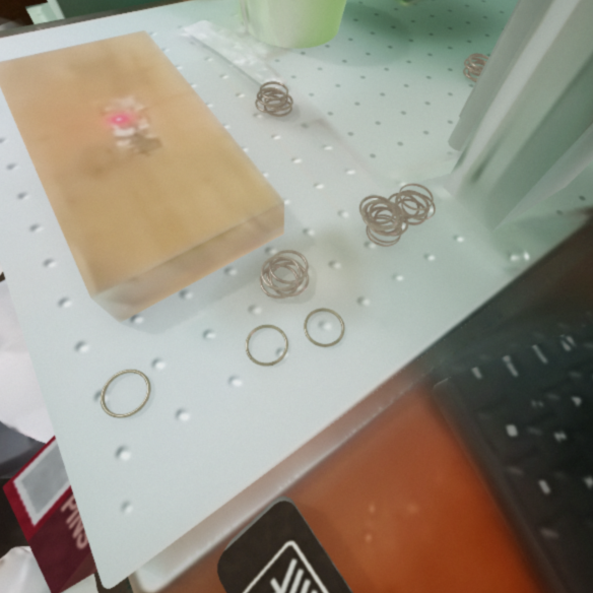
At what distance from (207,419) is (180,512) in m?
0.033

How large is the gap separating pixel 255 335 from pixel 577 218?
211mm

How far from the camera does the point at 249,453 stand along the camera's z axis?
0.137m

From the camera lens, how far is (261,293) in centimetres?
16.9

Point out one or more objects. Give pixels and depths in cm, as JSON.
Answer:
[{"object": "wooden block", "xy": [137, 130], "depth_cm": 17.9}, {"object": "clear plastic bag", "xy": [243, 54], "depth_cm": 25.4}]

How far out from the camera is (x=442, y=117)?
24.0 centimetres

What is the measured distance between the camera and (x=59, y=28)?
0.265 m

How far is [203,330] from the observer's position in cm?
15.9

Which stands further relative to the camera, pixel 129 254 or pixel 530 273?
pixel 530 273

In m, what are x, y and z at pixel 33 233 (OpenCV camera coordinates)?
(-0.139, -0.034, 0.179)

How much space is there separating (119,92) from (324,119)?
128mm

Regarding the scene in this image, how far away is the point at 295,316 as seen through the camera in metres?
0.165

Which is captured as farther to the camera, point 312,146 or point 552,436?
point 312,146

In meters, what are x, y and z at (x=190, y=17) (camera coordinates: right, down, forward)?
(-0.091, -0.239, 0.283)

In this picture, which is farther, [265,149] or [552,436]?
[265,149]

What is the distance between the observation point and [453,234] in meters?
0.192

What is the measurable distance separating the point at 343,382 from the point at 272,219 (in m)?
0.086

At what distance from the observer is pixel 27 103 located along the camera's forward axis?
0.185 metres
